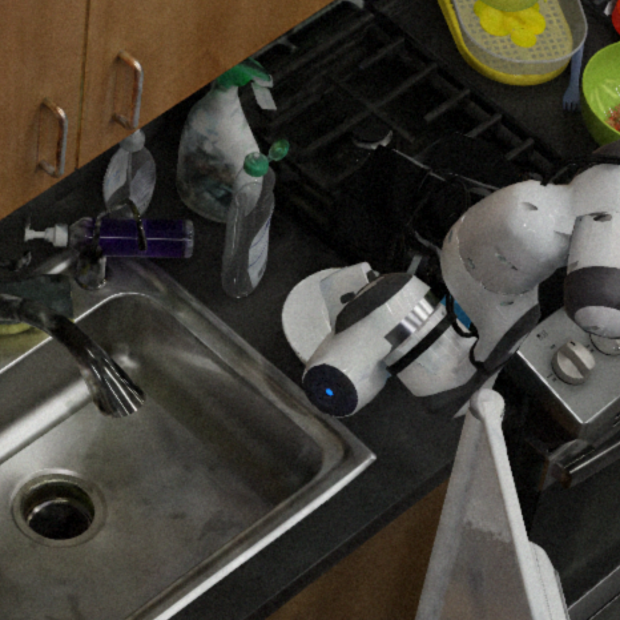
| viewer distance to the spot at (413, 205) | 14 feet |
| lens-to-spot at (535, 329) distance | 14 feet |
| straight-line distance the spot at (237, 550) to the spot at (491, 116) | 2 feet |
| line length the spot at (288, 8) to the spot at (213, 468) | 2 feet |
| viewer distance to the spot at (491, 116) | 15 feet |
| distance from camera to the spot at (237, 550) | 13 feet |
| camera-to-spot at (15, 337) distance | 14 feet |
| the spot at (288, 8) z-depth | 13 feet |
